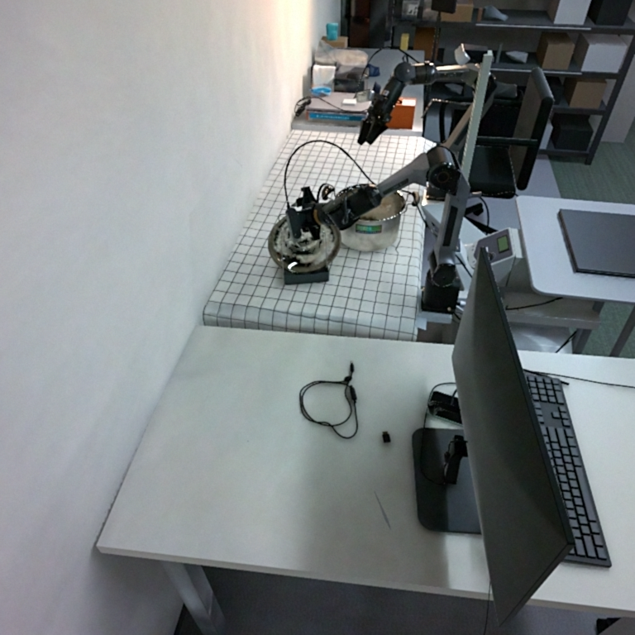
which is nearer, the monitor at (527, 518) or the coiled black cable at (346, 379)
monitor
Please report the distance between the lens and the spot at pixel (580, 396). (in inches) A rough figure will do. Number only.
47
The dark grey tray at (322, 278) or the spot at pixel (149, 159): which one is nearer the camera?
spot at pixel (149, 159)
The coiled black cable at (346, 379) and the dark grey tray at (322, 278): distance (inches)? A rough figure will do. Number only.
15
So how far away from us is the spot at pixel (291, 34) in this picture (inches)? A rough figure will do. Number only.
85
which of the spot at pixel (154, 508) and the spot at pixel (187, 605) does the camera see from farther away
spot at pixel (187, 605)
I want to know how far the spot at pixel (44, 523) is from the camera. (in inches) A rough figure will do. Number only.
32
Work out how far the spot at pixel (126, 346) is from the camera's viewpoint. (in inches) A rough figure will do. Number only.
40
